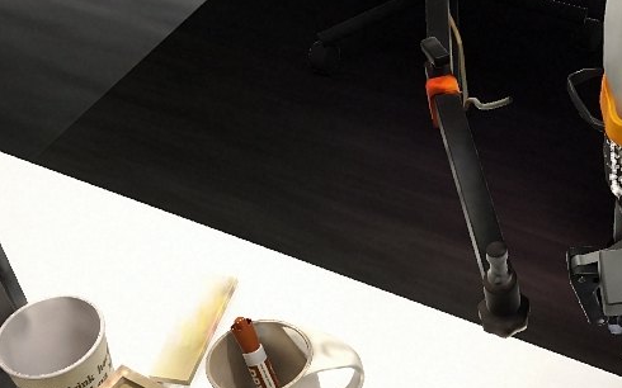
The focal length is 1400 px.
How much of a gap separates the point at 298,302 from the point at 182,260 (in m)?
0.14

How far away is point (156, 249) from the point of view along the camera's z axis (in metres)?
1.36

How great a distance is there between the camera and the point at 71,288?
1343 mm

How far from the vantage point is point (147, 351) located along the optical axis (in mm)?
1265

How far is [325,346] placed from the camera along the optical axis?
110.5cm

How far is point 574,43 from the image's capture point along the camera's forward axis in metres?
2.69

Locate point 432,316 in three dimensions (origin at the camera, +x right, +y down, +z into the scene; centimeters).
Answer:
(10.7, 10.9, 123.6)

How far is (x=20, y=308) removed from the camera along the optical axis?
1157 mm

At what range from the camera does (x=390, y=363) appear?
3.952ft

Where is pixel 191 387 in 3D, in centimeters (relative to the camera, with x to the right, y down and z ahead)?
(-10.5, 16.9, 122.4)

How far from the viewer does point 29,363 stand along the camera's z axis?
3.859ft

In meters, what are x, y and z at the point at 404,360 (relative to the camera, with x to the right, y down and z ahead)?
(0.080, 0.144, 1.204)

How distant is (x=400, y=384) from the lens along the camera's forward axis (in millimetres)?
1185
